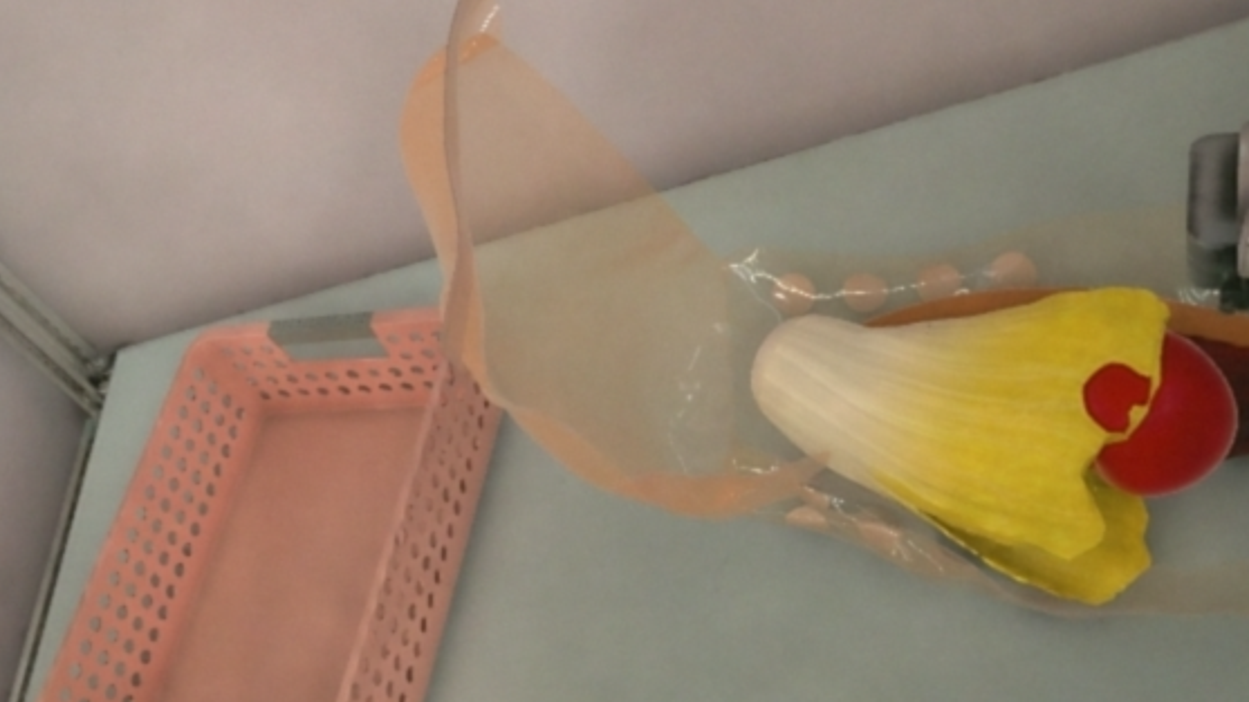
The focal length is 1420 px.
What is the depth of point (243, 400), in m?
0.972
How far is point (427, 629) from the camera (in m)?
0.793
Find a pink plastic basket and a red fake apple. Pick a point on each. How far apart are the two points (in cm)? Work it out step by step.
Pink plastic basket: at (312, 546), depth ≈ 89.5 cm
Red fake apple: at (1189, 425), depth ≈ 59.7 cm
Gap across the image ≈ 40.8 cm
Depth gap = 89.5 − 59.7 = 29.8 cm
Total distance = √(gap across the image² + depth gap²) = √(40.8² + 29.8²) = 50.5 cm
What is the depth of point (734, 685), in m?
0.710
